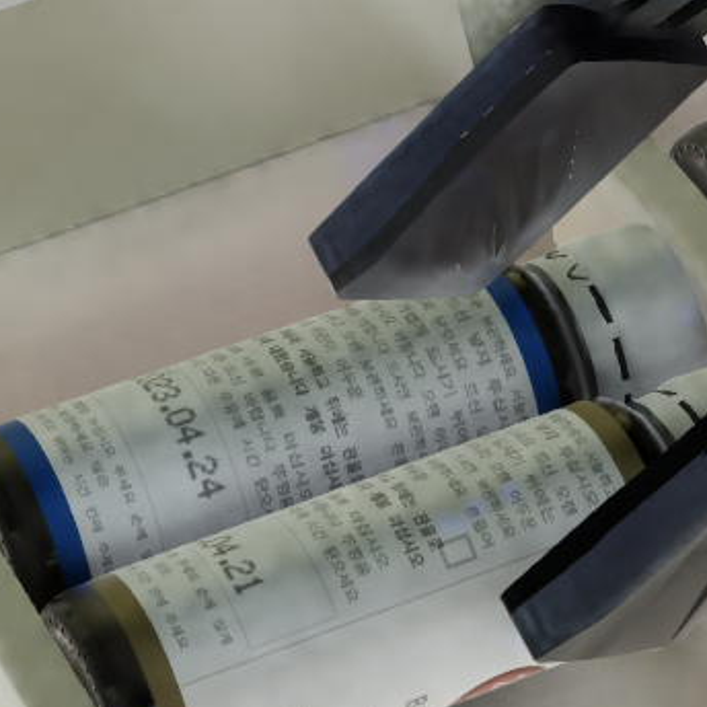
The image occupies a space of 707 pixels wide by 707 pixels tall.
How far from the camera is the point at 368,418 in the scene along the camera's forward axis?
0.460 meters

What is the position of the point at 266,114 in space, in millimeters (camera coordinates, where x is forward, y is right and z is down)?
(488, -9, -26)

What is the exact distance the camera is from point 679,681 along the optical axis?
46.3 centimetres

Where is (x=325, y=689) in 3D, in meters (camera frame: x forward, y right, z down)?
(0.440, -0.003, 0.033)

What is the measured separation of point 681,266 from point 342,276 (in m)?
0.061

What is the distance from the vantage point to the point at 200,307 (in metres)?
0.493

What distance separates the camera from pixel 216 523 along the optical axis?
0.455 meters

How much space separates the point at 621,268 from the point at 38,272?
0.061 meters

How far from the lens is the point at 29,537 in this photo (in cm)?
44.9

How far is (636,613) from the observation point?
0.409 metres

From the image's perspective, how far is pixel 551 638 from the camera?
407mm

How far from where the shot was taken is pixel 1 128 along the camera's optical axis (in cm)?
48.7

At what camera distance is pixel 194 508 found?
45.4cm

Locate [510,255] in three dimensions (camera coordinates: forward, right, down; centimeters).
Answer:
(43.4, 1.5, -0.9)
